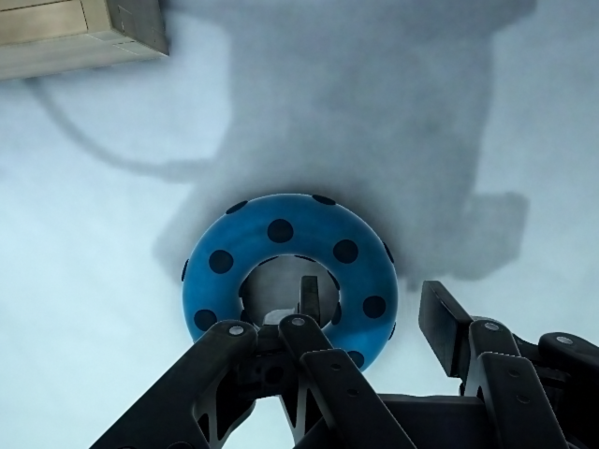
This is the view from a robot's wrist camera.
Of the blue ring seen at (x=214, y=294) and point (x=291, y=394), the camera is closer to point (x=291, y=394).
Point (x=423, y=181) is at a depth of 7.0 inches.
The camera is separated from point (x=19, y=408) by 8.3 inches.
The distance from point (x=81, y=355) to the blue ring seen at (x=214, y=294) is 3.8 inches.
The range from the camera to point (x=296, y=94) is 6.6 inches.
